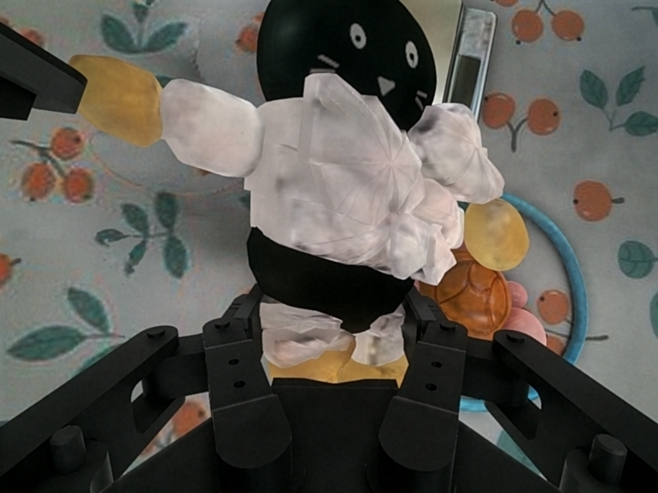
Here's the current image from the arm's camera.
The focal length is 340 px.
Fingertips to the blue ring at (579, 335), what's the distance, in inches?
Answer:
Measured at the fingertips, my distance to the blue ring at (579, 335) is 6.1 inches.
